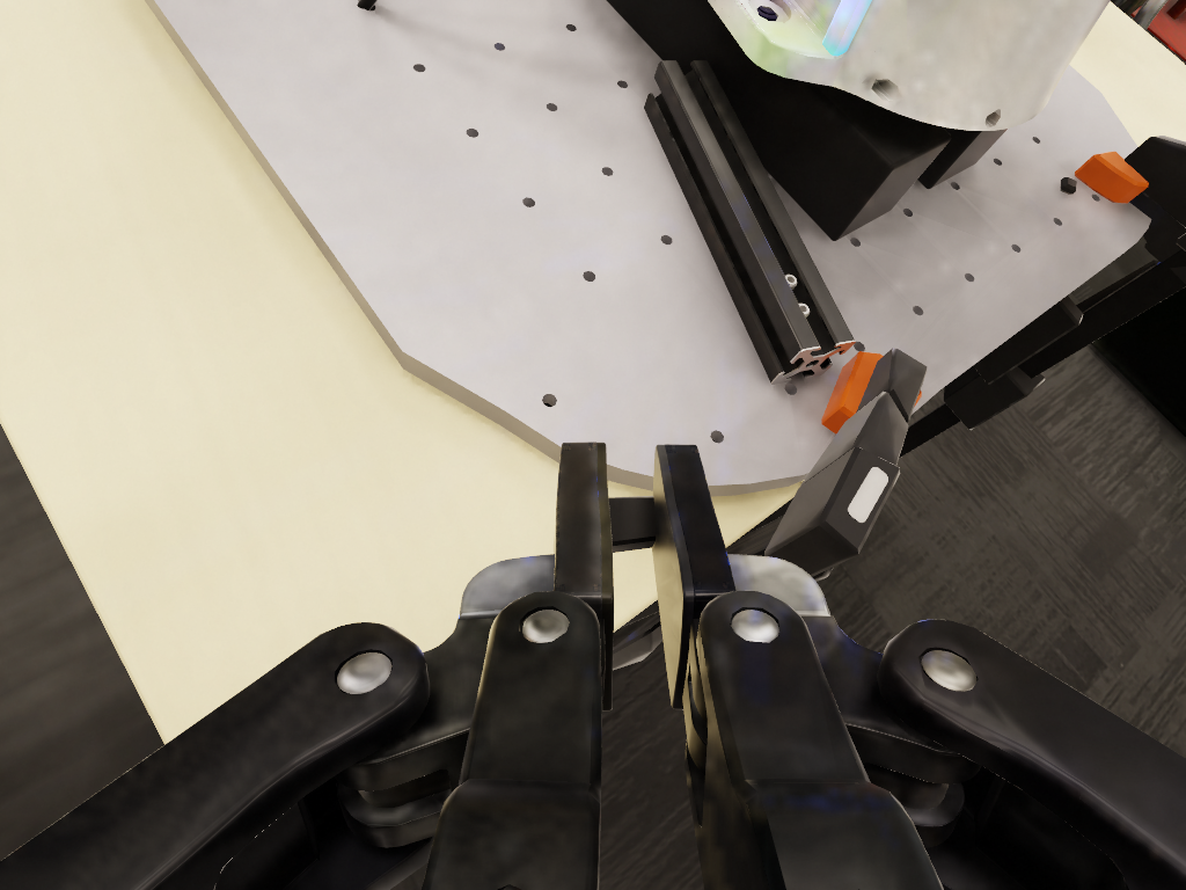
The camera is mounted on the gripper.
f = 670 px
I'm curious how wide the slotted rail seen at [732, 182] is. Tell me briefly. It measures about 3.4 cm.
